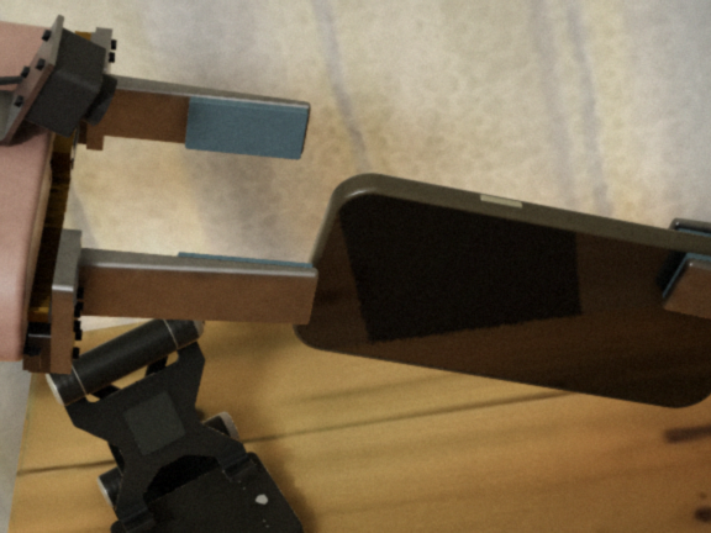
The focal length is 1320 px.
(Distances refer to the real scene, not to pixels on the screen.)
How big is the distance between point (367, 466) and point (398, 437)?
0.03 meters

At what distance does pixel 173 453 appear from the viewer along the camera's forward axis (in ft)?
2.41

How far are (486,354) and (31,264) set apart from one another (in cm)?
18.0

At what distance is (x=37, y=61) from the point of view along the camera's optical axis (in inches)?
15.59

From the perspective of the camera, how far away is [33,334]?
0.39 m

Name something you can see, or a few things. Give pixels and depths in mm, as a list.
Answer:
- phone (521, 326): 482 mm

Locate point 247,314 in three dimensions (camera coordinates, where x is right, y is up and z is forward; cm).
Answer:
(-3.4, -1.5, 41.8)

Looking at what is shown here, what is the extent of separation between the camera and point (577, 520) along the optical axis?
0.73 meters

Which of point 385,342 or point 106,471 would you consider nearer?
point 385,342

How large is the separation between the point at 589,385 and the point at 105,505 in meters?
0.39

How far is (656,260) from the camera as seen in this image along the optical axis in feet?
1.52

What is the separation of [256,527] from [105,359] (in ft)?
0.43

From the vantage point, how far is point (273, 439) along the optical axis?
0.81 m

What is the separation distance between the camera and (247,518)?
0.74 metres

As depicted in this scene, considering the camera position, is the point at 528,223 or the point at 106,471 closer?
the point at 528,223

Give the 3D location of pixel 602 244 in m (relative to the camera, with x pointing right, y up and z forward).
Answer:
(0.085, 0.007, 0.456)

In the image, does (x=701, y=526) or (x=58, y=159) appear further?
(x=701, y=526)

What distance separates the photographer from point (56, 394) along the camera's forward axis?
2.256ft
